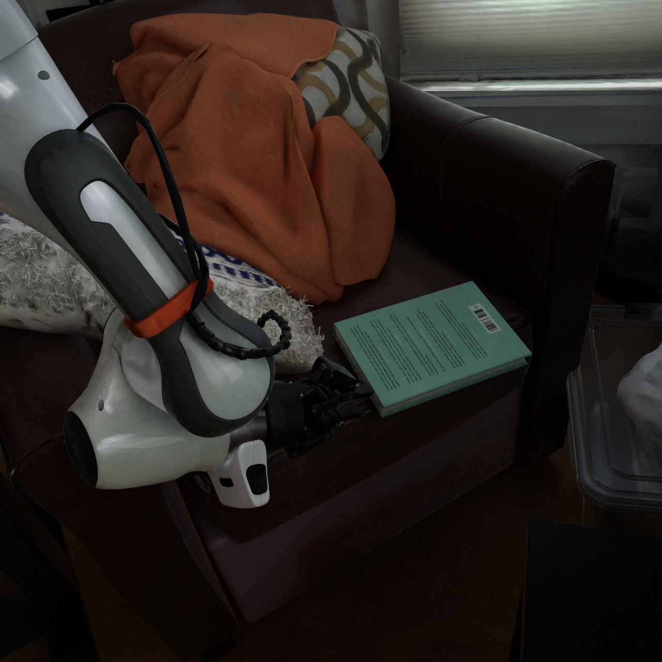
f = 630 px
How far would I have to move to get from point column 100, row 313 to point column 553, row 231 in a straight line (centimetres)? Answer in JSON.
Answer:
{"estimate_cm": 61.1}
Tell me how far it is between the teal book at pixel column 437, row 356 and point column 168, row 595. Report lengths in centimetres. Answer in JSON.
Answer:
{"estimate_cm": 51.9}
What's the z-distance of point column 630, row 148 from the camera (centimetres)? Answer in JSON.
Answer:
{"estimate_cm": 146.5}
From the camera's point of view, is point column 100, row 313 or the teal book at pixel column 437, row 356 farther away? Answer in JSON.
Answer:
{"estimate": "teal book at pixel column 437, row 356"}
